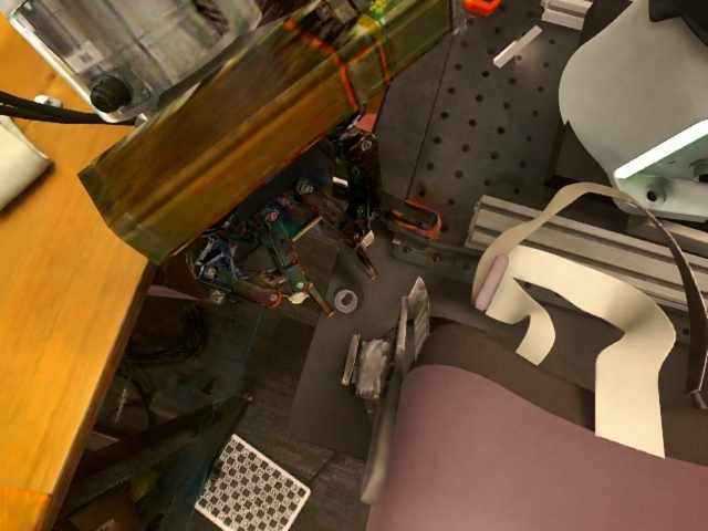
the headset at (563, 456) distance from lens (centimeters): 14.7
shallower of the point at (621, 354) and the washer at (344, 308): point at (621, 354)
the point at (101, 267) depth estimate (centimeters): 33.0
